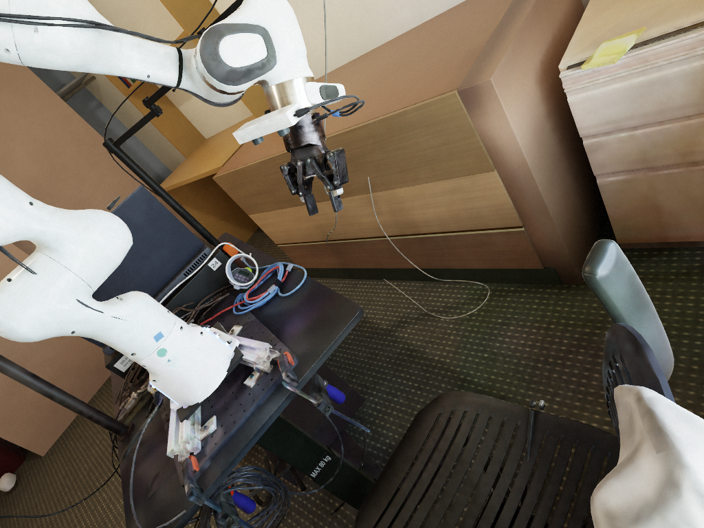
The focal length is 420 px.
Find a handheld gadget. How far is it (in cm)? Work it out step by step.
Position in the image: (240, 278)
Edge pixels: (242, 253), (242, 288)
Apparent span = 288 - 253 = 35 px
Real span ≈ 10.1 cm
Depth = focal length * real span / apparent span = 420 * 10.1 / 35 = 121.2 cm
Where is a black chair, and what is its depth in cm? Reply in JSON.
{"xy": [629, 364], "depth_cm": 36.4}
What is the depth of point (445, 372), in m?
1.486
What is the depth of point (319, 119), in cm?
68.6
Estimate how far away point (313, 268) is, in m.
2.366
